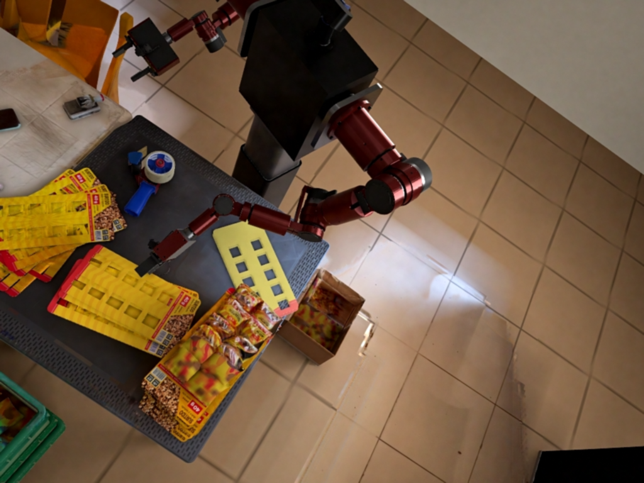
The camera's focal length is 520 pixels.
> Estimate the real-world distance between the tape dispenser near (x=142, y=170) and the green plastic crate near (x=7, y=456). Answer in a sentence.
The segment joining the tape dispenser near (x=142, y=170) and the green plastic crate near (x=7, y=456) has a length of 0.9 m.
> How far is the green plastic crate near (x=7, y=456) from where the picture was taken? Answer in a sentence.
From where the picture was taken, the green plastic crate near (x=7, y=456) is about 1.3 m away.
> How much is the distance from the yellow card near (x=168, y=326) to the fanned yellow cards near (x=104, y=229)? Answer in a sentence.
The yellow card near (x=168, y=326) and the fanned yellow cards near (x=104, y=229) are 0.4 m apart.
> How far is the yellow card near (x=168, y=326) from where the picture was taken? Answer in a sentence.
From where the picture was taken, the yellow card near (x=168, y=326) is about 1.4 m away.
> Estimate the camera's range to point (x=107, y=192). Answer in a sentence.
The estimated depth of point (x=107, y=192) from the camera is 1.6 m.
> The tape dispenser near (x=142, y=170) and the filled display card near (x=233, y=327): which of them is farther from the lens? Answer in a sentence.
Given the tape dispenser near (x=142, y=170) and the filled display card near (x=233, y=327), the farther one from the lens is the tape dispenser.
> Which lies at the greater depth: point (x=249, y=252) or point (x=39, y=37)? Answer in a sentence.
Comparing how far point (x=249, y=252) and point (x=39, y=37) are from the camera, the farther is point (x=39, y=37).
